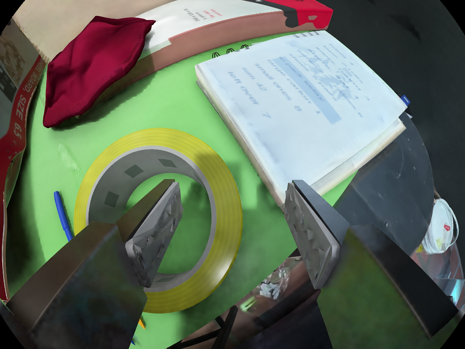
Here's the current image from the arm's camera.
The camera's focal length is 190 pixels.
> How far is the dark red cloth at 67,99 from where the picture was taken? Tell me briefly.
Estimated at 12.3 cm.
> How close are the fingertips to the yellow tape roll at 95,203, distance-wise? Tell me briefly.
approx 9.2 cm
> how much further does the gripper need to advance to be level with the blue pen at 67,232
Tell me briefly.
The blue pen at 67,232: 2.8 cm.
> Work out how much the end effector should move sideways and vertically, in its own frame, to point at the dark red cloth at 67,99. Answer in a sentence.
Move 16.5 cm to the left and 6.3 cm up.
